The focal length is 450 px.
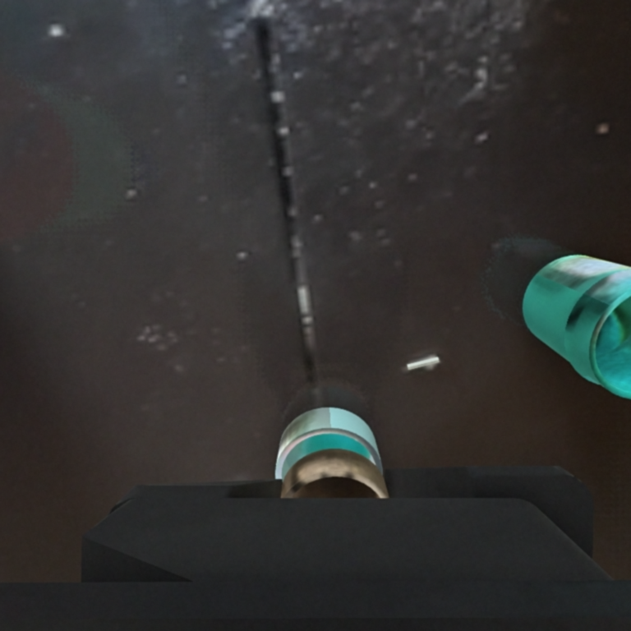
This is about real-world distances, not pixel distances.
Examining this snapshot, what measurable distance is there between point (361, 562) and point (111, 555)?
0.113ft

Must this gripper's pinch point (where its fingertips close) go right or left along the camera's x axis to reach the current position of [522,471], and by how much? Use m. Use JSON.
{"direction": "right", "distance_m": 0.029}

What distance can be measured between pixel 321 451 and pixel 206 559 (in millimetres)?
83

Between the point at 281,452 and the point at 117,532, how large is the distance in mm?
95

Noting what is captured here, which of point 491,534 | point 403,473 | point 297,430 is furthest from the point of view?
point 297,430

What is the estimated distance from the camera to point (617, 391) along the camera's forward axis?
0.121 m

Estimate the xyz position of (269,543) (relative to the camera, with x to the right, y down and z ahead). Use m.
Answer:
(-0.007, 0.032, 0.064)

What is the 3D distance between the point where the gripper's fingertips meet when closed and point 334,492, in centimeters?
0.1

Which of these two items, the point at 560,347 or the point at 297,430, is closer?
the point at 560,347

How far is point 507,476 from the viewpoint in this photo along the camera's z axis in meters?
0.074

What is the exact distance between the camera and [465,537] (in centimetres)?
6.2

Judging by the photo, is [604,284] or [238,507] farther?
[604,284]

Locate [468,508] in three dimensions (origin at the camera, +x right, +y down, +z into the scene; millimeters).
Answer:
(24, 30, 70)

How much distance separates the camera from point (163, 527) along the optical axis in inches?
2.62

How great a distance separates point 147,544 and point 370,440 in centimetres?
10.5

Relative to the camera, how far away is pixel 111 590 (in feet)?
0.161

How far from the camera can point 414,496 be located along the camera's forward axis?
0.358 feet

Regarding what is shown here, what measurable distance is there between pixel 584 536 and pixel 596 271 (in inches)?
3.23

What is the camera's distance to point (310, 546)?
0.208ft

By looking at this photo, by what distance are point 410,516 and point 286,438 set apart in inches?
3.83

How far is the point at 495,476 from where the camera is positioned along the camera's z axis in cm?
7.4

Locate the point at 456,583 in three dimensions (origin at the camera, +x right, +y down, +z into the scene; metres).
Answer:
(0.016, 0.030, 0.050)

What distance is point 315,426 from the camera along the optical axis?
0.156 m

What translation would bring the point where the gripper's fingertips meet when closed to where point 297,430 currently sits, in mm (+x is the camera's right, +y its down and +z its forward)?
(-12, -18, 11)

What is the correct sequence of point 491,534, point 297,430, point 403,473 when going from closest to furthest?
point 491,534 → point 403,473 → point 297,430
